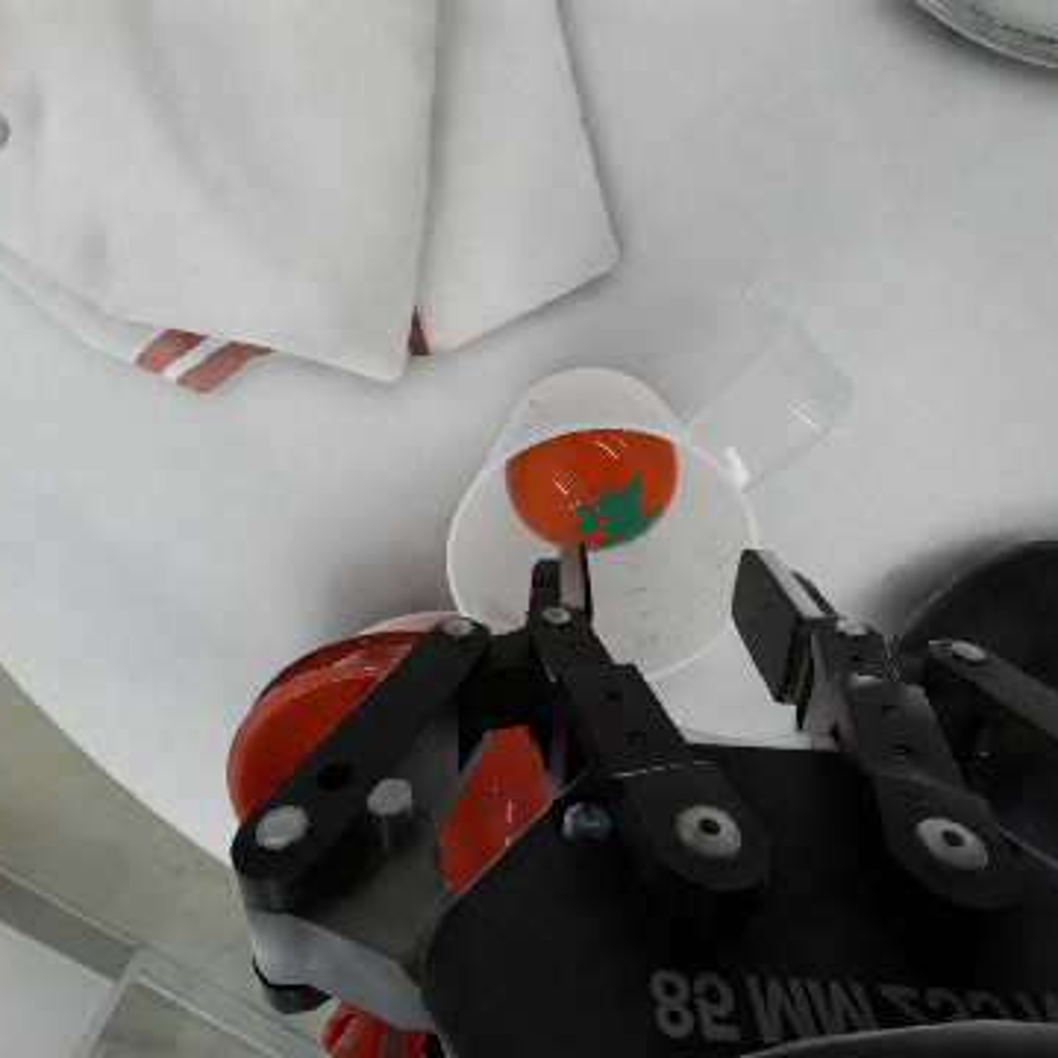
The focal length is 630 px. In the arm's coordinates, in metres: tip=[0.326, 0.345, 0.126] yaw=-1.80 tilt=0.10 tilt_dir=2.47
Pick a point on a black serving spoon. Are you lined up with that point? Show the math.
Black serving spoon: at (994, 601)
Spot straight below the gripper: (644, 511)
Error right in the picture: about 0.153 m
Error up in the picture: about -0.054 m
Picture right, in the arm's axes = (cos(yaw), sin(yaw)) = (cos(-1.80), sin(-1.80)) = (-0.227, -0.974)
Picture up, in the arm's axes = (-sin(yaw), cos(yaw)) = (0.974, -0.227)
Move = error right * picture right + error up * picture up = 0.153 * (-0.227, -0.974) + (-0.054) * (0.974, -0.227) = (-0.087, -0.137) m
Goal = tip + move = (0.326, 0.345) + (-0.087, -0.137) = (0.239, 0.208) m
Length of the move = sqrt((-0.087)^2 + (-0.137)^2) = 0.162 m
Lined up (within 0.02 m)? 0.162 >= 0.02, so no
